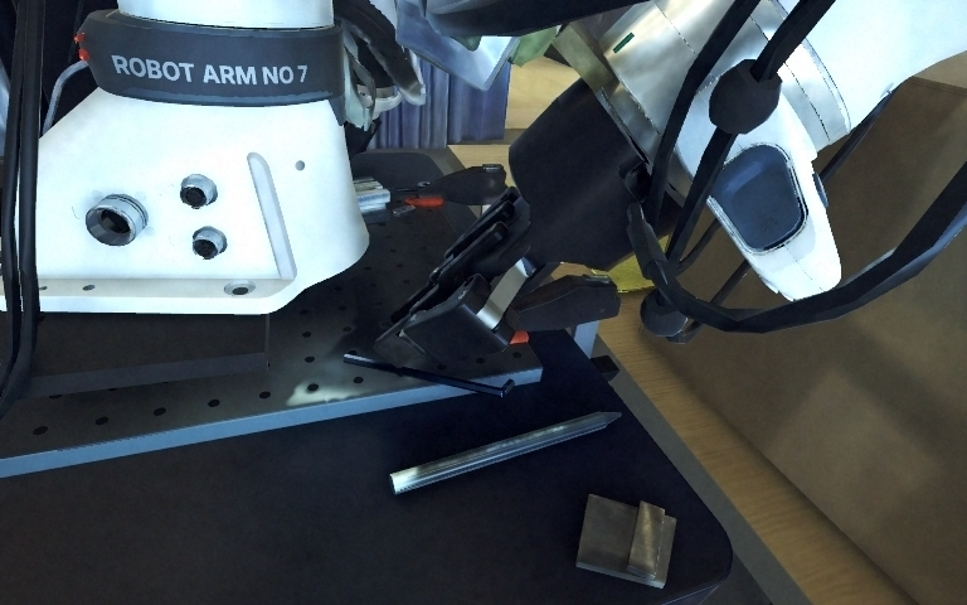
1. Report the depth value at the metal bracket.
Close to 24.1 centimeters.
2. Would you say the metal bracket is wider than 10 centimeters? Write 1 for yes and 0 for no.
0
